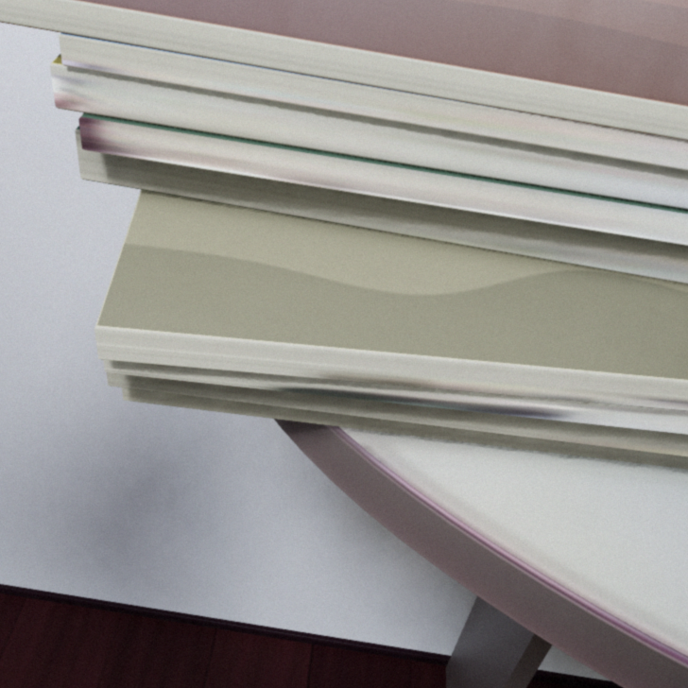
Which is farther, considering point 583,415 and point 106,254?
point 106,254

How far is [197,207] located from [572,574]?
0.418 ft

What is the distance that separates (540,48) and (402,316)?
0.217ft

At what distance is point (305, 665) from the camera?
936 mm

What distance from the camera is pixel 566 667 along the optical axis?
3.123 ft

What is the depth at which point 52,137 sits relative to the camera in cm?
56.8

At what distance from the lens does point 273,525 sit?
32.59 inches

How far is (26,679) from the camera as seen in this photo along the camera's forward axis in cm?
87.3

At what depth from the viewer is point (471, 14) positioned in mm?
198

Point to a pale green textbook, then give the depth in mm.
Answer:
[448, 182], 187 mm

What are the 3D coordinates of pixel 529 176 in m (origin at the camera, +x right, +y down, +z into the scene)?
(0.041, -0.037, 0.186)

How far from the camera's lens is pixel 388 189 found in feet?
0.621

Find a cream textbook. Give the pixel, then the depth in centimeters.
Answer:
(632, 340), 18.4 centimeters

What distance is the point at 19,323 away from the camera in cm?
67.9

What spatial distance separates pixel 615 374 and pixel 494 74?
67 millimetres

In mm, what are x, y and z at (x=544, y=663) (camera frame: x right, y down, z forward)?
(240, 385, 951)

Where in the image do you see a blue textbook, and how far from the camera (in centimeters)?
(569, 137), 17.7 centimeters

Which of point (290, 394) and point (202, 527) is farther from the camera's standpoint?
point (202, 527)

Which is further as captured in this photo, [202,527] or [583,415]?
[202,527]

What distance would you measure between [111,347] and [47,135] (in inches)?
18.08
